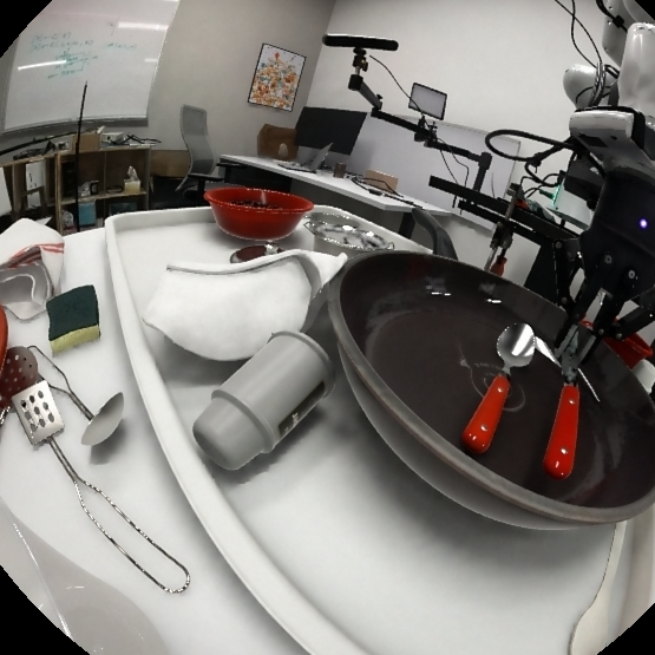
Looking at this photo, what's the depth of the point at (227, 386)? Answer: Depth: 12.4 cm.
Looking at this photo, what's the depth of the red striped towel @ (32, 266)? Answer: Depth: 18.1 cm.
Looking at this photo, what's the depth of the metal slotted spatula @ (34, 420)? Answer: Depth: 10.2 cm.
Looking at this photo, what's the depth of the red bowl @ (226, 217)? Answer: Depth: 34.9 cm.
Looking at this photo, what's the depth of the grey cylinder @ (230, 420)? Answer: Depth: 11.2 cm.
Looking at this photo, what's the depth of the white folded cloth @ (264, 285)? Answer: Depth: 19.2 cm.
